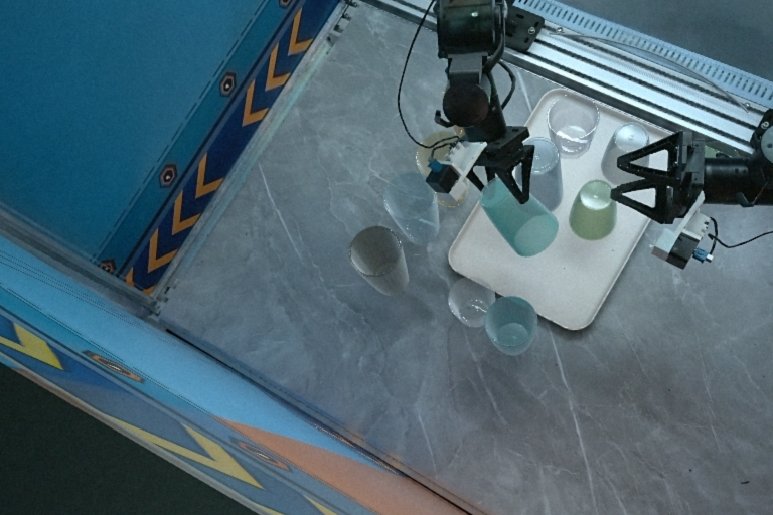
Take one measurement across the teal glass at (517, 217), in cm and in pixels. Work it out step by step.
Physical size ~ 13.2 cm
Endpoints: (485, 185), (547, 247)
Size in the image = sqrt((547 - 485)**2 + (247 - 185)**2) = 88 px
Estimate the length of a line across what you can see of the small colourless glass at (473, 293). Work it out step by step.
Physical size ~ 7.7 cm
Endpoints: (460, 320), (481, 277)
Size in the image = sqrt((481 - 460)**2 + (320 - 277)**2) = 48 px
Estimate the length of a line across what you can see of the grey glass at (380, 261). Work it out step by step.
Physical size ~ 8.0 cm
Endpoints: (364, 278), (400, 241)
Size in the image = sqrt((400 - 364)**2 + (278 - 241)**2) = 52 px
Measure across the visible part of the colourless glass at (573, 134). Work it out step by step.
Physical size ~ 11.0 cm
Endpoints: (573, 92), (573, 158)
Size in the image = 158 - 92 = 66 px
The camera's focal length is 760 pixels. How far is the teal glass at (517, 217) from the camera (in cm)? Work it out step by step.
Distance from the camera = focal length * physical size / size in the image = 760 * 13.2 / 88 = 114.0 cm
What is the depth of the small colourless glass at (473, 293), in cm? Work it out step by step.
Distance from the camera = focal length * physical size / size in the image = 760 * 7.7 / 48 = 121.9 cm
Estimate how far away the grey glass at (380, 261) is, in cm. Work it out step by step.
Distance from the camera = focal length * physical size / size in the image = 760 * 8.0 / 52 = 116.9 cm
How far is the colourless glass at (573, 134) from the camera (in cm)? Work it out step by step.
Distance from the camera = focal length * physical size / size in the image = 760 * 11.0 / 66 = 126.7 cm
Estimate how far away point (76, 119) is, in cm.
109.7
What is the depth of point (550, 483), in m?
1.195
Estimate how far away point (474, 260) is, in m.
1.298
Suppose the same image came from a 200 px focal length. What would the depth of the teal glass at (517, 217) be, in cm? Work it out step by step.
Distance from the camera = focal length * physical size / size in the image = 200 * 13.2 / 88 = 30.0 cm
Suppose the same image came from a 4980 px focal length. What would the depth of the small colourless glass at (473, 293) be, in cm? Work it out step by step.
Distance from the camera = focal length * physical size / size in the image = 4980 * 7.7 / 48 = 798.9 cm
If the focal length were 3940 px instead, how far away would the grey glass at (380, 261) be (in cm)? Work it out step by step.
Distance from the camera = focal length * physical size / size in the image = 3940 * 8.0 / 52 = 606.2 cm
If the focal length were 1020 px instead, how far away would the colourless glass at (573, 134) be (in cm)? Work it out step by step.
Distance from the camera = focal length * physical size / size in the image = 1020 * 11.0 / 66 = 170.0 cm
